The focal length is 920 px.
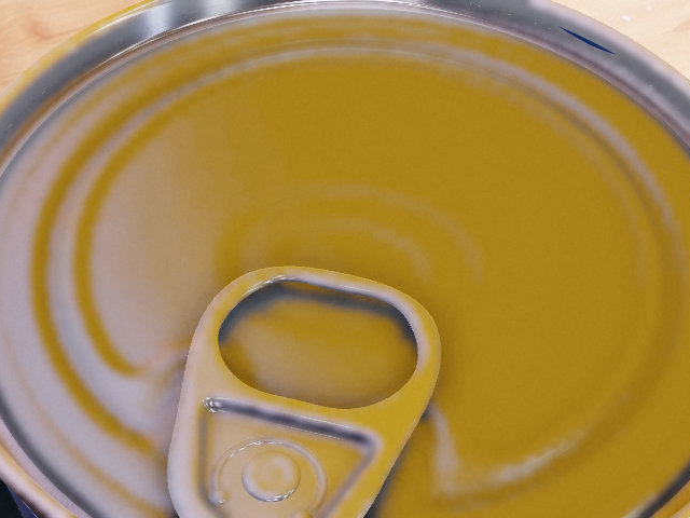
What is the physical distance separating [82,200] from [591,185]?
0.056 metres

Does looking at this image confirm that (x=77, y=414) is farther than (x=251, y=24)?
No

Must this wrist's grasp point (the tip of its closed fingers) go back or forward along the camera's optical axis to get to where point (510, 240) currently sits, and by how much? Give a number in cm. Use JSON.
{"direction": "back", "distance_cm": 4.3}

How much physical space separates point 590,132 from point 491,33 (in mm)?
20

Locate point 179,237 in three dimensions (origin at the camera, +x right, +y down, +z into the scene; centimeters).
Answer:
(-1.7, -0.2, 9.7)

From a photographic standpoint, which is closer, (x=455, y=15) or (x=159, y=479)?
(x=159, y=479)

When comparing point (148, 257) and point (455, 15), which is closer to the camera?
point (148, 257)

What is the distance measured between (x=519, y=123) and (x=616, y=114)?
0.011 metres

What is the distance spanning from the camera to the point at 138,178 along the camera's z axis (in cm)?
10.3

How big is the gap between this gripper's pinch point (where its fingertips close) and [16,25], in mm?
193

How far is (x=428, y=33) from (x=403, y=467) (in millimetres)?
63

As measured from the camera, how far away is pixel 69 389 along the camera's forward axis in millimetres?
83

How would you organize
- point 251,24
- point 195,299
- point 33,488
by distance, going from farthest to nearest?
point 251,24
point 195,299
point 33,488

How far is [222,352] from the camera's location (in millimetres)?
87

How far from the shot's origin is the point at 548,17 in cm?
11.8

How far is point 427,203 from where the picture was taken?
0.333 ft

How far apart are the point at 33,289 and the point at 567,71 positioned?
68 millimetres

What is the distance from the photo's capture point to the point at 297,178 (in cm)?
10.4

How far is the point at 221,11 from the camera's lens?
12.1 centimetres

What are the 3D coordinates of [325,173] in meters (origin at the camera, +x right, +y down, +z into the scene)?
(-0.002, -0.010, 0.104)

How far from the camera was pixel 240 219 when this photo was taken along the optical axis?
0.100m

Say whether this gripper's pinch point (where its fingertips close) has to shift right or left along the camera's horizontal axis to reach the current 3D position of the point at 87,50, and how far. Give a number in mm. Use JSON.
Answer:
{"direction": "left", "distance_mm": 32}

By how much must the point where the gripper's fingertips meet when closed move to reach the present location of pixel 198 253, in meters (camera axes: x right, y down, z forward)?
(-0.016, -0.018, -0.045)

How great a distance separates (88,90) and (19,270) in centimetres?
2.8

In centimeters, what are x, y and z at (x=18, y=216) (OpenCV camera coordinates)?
(-3.4, -0.4, 9.7)

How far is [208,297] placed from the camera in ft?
0.301

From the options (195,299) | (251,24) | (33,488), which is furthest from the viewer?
(251,24)
